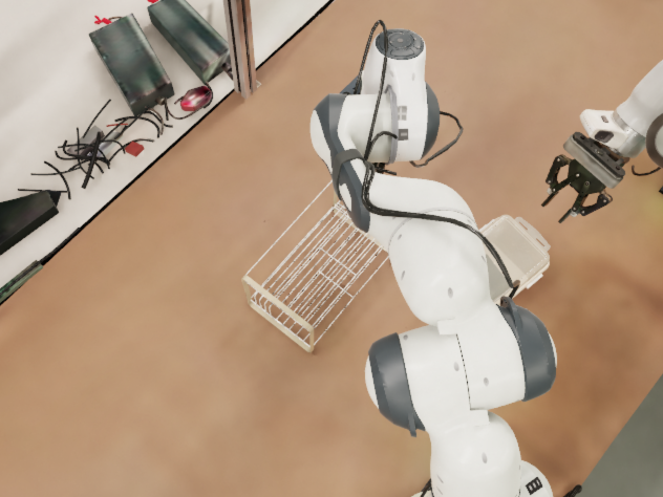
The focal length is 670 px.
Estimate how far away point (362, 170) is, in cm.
85.4
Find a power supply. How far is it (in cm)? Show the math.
Position in the image: (171, 11)
Edges: (174, 49), (206, 21)
Span in the image = sqrt((206 - 174)^2 + (49 - 21)^2) = 43 px
Actual span ≈ 10.3 cm
Depth = focal length * actual span / span in the image = 670 * 10.3 / 43 = 160.5 cm
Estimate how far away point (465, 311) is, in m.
0.735
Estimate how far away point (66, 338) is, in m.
1.421
